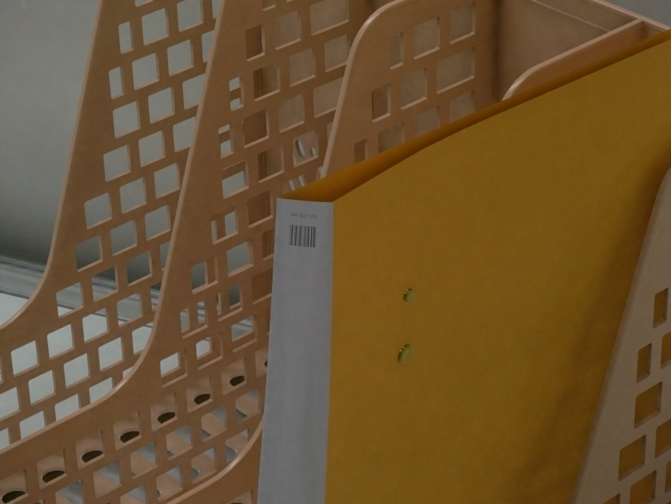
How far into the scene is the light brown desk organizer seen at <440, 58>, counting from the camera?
88.3 centimetres
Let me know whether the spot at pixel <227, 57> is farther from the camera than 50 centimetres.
Yep
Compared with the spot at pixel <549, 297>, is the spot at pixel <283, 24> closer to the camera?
Nope
